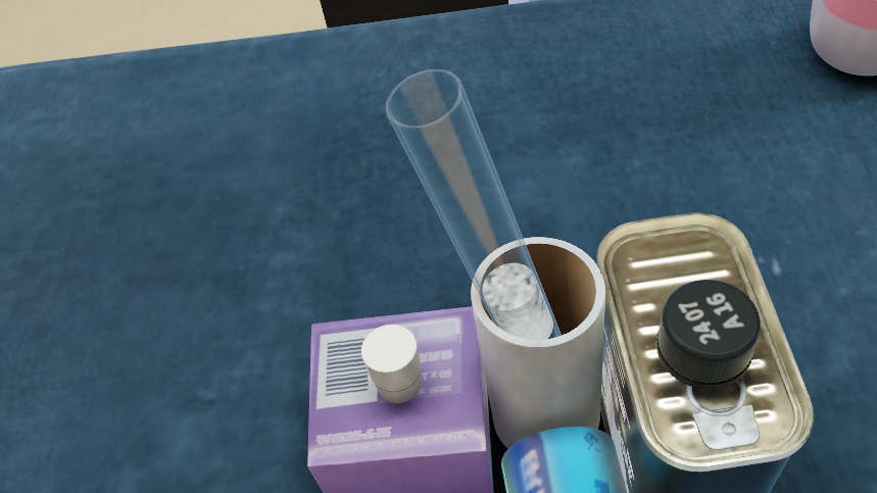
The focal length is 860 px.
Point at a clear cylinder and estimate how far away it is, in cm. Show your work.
Position in the image: (480, 240)
Opposite edges: (442, 222), (506, 197)
Apparent span = √((506 - 442)² + (222 - 197)²) = 69 px
Real span ≈ 2.0 cm
Distance = focal length · real span / apparent span = 860 · 2.0 / 69 = 24.9 cm
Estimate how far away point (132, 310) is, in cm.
42.0
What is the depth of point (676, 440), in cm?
26.7
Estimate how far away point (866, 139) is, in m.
0.45
